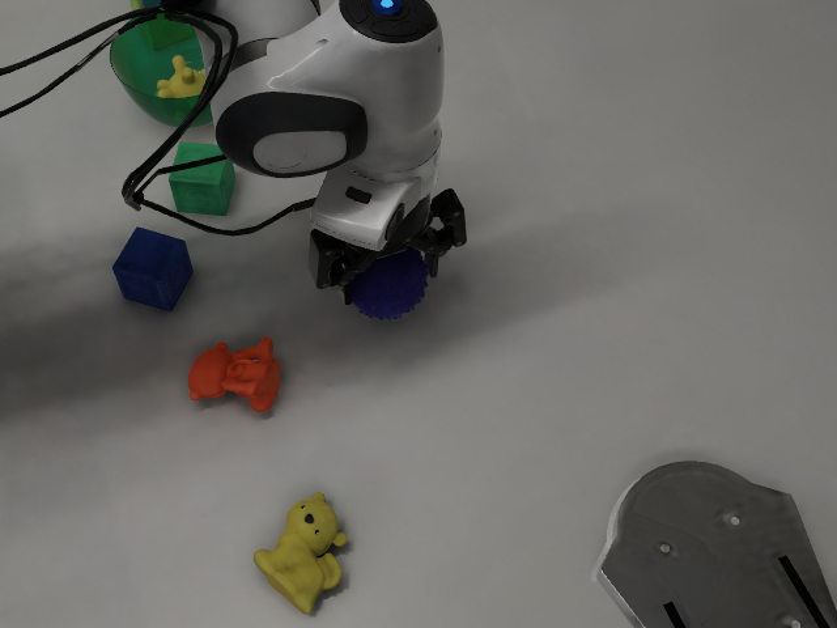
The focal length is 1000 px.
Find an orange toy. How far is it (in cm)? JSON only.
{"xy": [229, 373], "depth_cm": 93.0}
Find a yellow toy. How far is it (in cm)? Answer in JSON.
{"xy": [298, 559], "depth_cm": 84.2}
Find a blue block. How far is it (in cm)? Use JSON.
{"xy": [166, 268], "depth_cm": 97.1}
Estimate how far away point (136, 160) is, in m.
1.116
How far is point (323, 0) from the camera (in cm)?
126.8
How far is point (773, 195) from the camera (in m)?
1.115
